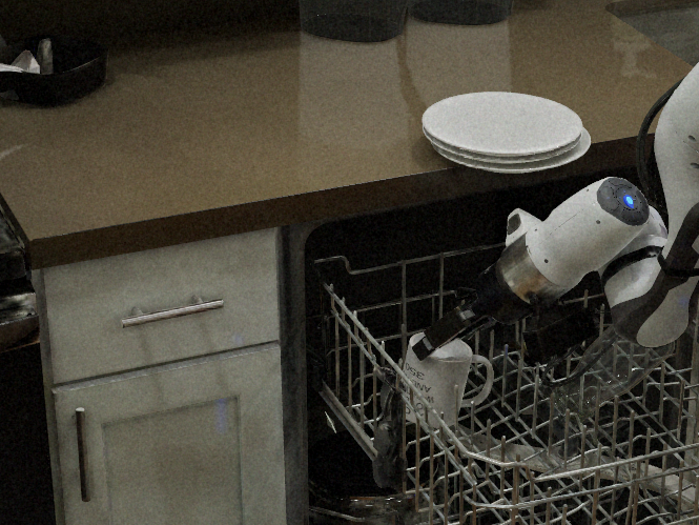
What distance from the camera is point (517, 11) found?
3.16 metres

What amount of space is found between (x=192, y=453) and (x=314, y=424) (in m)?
0.54

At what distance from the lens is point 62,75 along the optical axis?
110.33 inches

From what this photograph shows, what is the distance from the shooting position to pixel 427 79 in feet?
9.54

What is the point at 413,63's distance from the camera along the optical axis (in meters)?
2.96

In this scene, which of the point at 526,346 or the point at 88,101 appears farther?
the point at 88,101

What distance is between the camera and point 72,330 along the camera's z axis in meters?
2.54

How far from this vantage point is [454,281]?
3.45m

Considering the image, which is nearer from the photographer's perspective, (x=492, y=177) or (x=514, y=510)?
(x=514, y=510)

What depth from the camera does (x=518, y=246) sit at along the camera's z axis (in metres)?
2.54

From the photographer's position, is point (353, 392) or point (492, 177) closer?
point (492, 177)

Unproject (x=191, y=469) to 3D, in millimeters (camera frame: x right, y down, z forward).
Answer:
(-201, 264, 2696)

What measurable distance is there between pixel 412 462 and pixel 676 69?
0.66 m

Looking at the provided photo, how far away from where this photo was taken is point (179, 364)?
2.62 meters

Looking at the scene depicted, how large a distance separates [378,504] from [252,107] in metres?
0.57

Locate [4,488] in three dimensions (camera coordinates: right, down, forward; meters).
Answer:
(-0.417, 0.273, 2.553)

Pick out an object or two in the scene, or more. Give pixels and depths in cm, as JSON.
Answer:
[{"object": "white plate", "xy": [480, 115], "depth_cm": 270.5}, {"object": "dishwasher rack", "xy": [567, 456], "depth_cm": 256.0}]

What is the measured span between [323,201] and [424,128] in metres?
0.17
